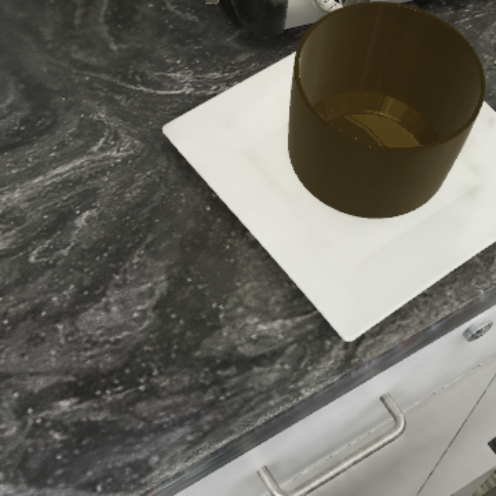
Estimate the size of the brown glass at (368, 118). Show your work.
Real span ≈ 12.8 cm
Endpoints: (326, 205), (423, 9)
Span in pixels = √((423 − 326)² + (205 − 9)²) = 219 px
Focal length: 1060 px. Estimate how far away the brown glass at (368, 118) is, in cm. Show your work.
Depth = focal length × real span / span in pixels = 1060 × 12.8 / 219 = 62.0 cm
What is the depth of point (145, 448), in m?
0.571
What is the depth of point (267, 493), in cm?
76.6
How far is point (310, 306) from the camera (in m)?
0.622
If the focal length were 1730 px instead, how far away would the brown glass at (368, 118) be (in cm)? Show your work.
Depth = focal length × real span / span in pixels = 1730 × 12.8 / 219 = 101.1 cm
